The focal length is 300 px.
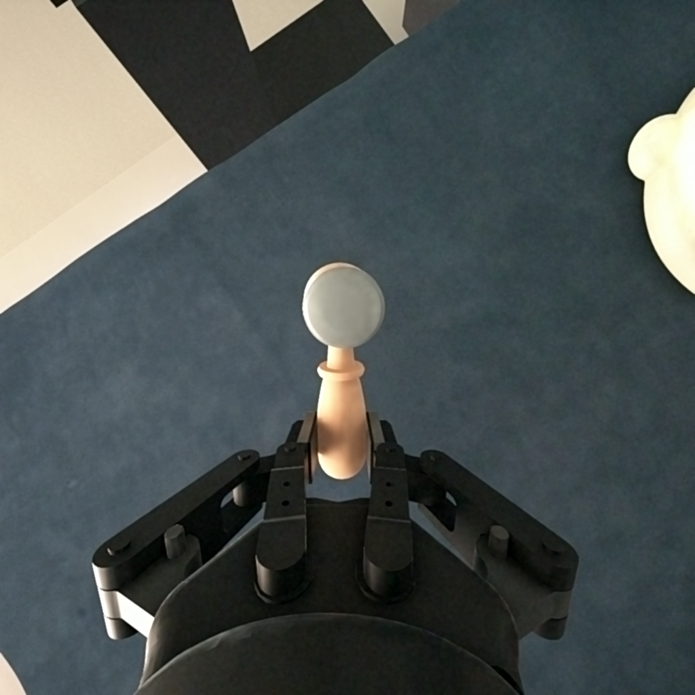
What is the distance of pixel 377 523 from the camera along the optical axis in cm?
8.0

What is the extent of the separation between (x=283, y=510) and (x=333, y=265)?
100 millimetres

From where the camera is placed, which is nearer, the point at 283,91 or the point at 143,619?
the point at 143,619

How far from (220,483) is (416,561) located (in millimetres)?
71

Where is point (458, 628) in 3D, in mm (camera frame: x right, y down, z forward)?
(24, 60, 63)

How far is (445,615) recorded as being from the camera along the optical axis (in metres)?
0.066

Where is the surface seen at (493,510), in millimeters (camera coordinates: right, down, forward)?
(47, 52, 95)

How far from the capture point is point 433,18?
1.800 ft

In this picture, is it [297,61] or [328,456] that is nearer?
[328,456]

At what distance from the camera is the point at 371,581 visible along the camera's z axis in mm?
70

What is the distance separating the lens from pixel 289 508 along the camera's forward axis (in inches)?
3.51

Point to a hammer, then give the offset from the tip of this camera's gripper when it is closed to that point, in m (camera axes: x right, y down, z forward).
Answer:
(348,290), offset (0.004, -0.070, -0.056)

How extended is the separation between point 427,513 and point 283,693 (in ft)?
0.330

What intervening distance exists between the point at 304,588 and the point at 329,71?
1134 millimetres

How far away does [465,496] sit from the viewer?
101 millimetres

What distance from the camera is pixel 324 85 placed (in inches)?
32.86

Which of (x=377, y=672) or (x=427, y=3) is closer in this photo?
(x=377, y=672)

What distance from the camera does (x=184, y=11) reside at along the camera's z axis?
31.2 centimetres
